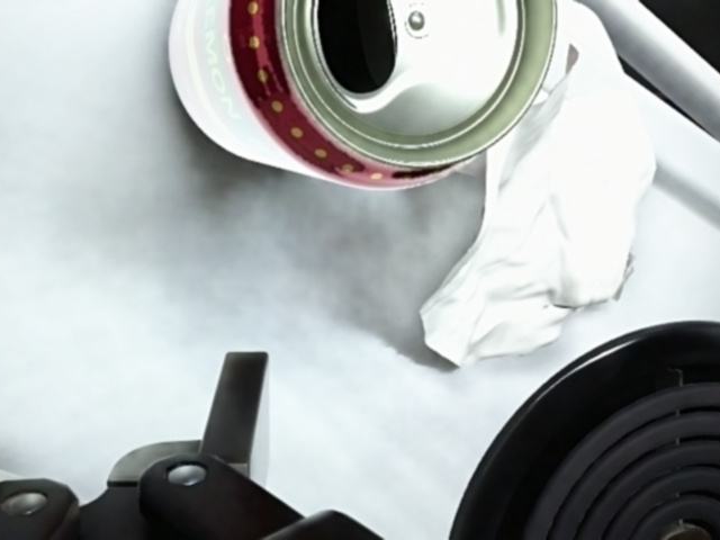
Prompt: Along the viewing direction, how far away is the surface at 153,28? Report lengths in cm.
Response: I'd say 27.1 centimetres.

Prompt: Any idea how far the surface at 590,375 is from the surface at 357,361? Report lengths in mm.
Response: Close to 88 millimetres.

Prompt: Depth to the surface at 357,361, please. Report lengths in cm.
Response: Approximately 31.0 centimetres.

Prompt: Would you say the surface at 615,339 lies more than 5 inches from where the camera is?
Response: Yes.

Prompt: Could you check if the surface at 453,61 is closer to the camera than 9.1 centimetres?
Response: No.

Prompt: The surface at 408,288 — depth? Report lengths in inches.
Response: Around 12.3 inches.

